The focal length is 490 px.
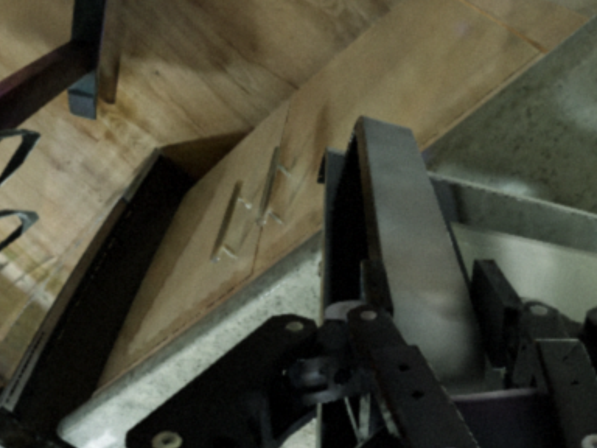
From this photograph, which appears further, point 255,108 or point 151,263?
point 255,108

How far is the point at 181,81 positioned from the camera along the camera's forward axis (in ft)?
4.028

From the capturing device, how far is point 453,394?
0.428ft

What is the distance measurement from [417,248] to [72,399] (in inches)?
29.01

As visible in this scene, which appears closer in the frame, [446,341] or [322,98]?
[446,341]

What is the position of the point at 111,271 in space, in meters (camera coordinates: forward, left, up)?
(0.949, 0.378, -0.100)

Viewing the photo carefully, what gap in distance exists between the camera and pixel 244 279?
59.1 cm

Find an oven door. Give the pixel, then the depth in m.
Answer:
[59, 296], 0.815 m

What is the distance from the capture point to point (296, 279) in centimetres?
43.7

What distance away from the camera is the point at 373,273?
0.154 meters

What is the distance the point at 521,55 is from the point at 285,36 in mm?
809

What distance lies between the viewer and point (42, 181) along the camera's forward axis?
143.0 cm

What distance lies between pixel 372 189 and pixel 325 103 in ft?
2.232

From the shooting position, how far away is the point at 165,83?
1.232 m

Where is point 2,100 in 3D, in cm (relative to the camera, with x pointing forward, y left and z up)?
(74.0, 52.4, 20.3)

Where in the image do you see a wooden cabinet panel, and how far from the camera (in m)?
[465, 52], 0.546 m

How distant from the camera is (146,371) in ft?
1.761

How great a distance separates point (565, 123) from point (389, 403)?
33.5 centimetres

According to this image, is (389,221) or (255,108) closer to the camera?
(389,221)
